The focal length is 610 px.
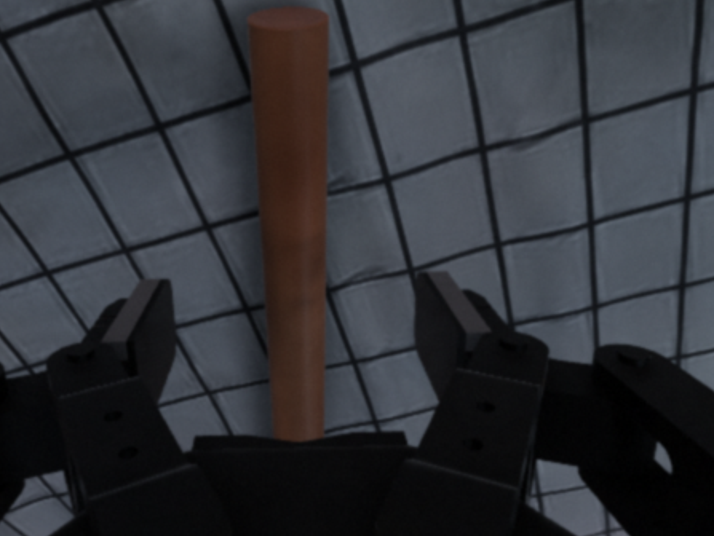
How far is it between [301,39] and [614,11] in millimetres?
109

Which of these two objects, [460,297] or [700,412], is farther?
[460,297]

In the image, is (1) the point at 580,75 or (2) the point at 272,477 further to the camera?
(1) the point at 580,75

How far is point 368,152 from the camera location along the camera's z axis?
9.10 inches

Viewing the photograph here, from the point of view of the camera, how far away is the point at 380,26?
206mm

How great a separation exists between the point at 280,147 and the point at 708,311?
0.723ft

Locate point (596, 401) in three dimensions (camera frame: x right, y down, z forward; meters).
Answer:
(0.039, 0.022, 0.110)

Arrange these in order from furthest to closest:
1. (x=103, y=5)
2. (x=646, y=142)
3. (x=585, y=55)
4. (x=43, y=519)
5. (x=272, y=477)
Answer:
(x=43, y=519), (x=646, y=142), (x=585, y=55), (x=103, y=5), (x=272, y=477)

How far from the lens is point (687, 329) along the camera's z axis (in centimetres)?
31.0

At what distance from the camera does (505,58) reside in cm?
21.8

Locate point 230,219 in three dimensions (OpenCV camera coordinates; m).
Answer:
(-0.052, -0.020, 0.246)

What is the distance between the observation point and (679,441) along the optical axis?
0.094 metres

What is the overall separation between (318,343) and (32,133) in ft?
0.462

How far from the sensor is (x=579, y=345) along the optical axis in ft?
1.015

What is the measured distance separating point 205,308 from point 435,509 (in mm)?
223

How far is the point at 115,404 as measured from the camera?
8.4 centimetres

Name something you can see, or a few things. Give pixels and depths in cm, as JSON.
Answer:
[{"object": "wooden stick", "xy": [281, 96], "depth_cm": 18.9}]

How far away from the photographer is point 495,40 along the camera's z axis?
0.701 feet
